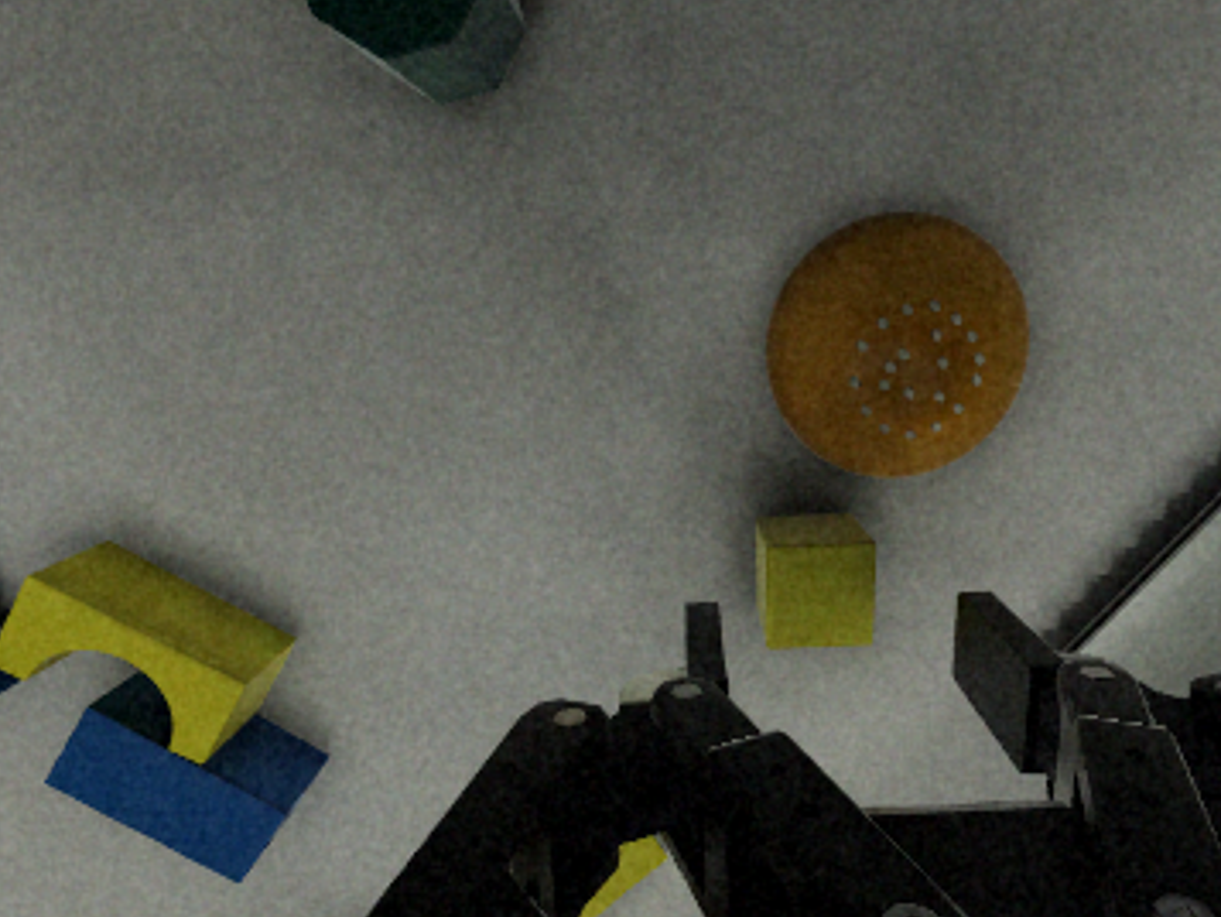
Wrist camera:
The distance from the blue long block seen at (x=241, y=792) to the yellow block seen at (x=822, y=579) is 17 cm.
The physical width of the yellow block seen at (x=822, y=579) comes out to 3 cm.
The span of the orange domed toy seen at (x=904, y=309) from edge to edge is 7 cm.
